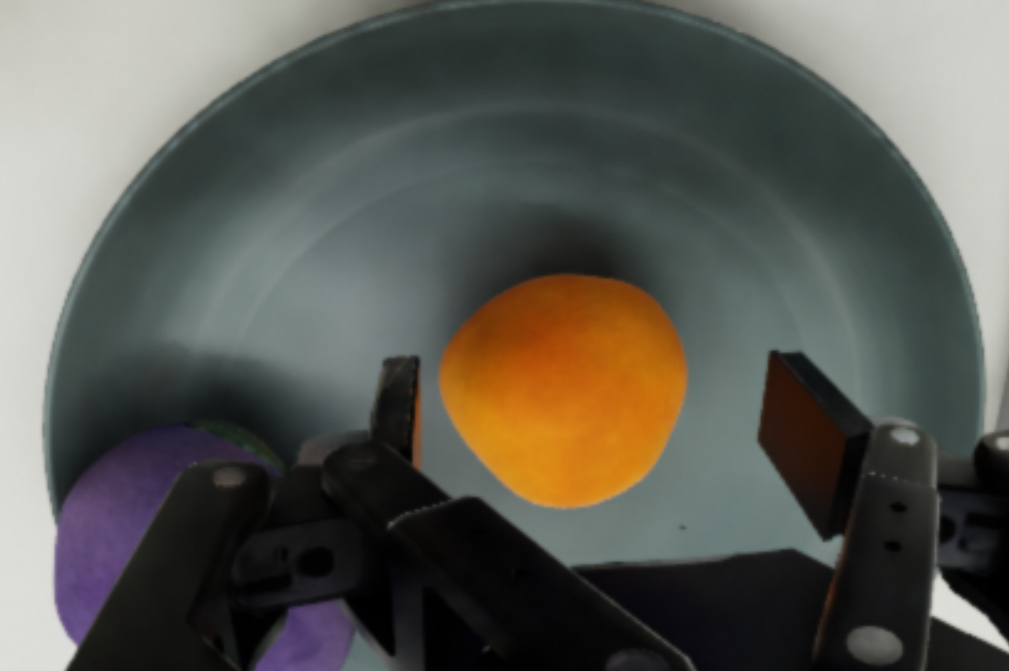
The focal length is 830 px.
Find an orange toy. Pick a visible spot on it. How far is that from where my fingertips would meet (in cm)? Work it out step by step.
Where the fingertips would meet: at (591, 383), depth ≈ 17.1 cm
Orange toy: at (600, 364), depth ≈ 17.0 cm
Ahead = object depth − fingertip depth = 17.0 − 17.1 = -0.1 cm
Right of the fingertips ≈ 0.2 cm
Down from the fingertips ≈ -0.4 cm
Straight-line distance = √(ahead² + right² + down²) = √((-0.1)² + 0.2² + (-0.4)²) = 0.5 cm
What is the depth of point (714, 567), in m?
0.096
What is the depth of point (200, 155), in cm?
18.1
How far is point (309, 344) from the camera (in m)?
0.216
